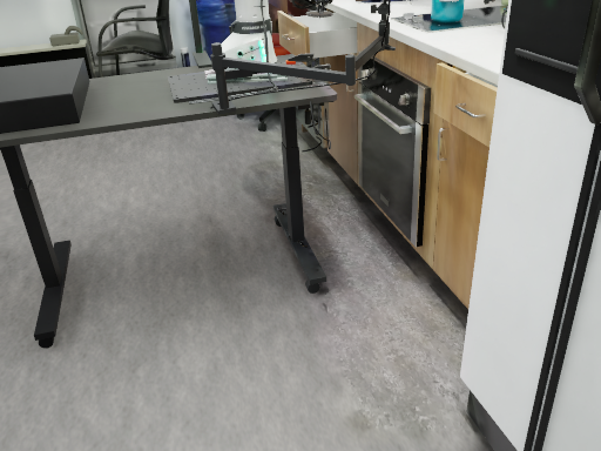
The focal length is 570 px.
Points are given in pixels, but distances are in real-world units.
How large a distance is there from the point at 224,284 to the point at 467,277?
92.5cm

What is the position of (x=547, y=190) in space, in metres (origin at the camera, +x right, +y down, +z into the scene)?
(0.463, -0.065, 1.072)

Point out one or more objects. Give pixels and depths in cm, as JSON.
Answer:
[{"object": "chair", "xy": [163, 52], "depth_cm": 395.2}, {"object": "oven door", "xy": [394, 166], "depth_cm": 214.4}]

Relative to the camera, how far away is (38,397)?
1.75 m

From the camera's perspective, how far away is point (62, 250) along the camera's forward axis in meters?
2.36

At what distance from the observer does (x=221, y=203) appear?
2.84m

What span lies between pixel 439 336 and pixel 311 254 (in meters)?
0.59

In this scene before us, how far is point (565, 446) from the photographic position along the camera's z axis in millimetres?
1155

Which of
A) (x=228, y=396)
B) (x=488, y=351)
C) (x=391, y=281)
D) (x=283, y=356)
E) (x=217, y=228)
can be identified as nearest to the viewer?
(x=488, y=351)

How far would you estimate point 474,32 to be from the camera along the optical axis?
1.85 metres

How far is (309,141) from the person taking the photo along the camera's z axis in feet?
11.52

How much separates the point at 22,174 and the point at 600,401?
69.99 inches

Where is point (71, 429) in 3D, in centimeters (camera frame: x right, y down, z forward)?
(-65.7, 58.3, 163.8)

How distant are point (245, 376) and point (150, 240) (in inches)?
39.75

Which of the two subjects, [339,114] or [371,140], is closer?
[371,140]

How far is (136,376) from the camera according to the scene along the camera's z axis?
1810mm

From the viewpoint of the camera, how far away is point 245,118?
3973mm

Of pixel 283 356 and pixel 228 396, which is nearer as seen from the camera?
pixel 228 396
